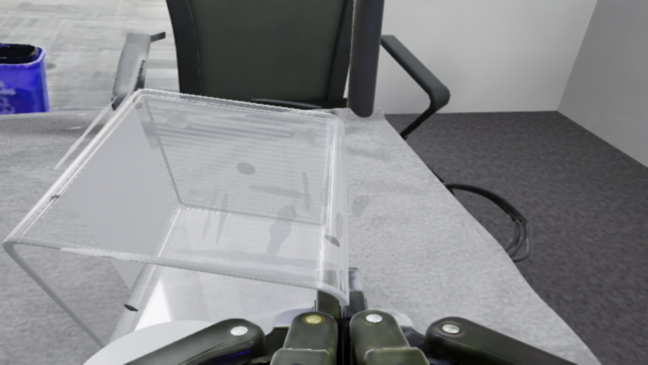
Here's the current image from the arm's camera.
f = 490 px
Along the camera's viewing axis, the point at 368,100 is 0.462 m out.
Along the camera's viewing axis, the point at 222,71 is 1.098 m out.
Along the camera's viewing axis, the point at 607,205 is 1.825 m out.
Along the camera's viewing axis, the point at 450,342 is 0.114 m out.
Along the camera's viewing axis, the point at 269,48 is 1.113 m out.
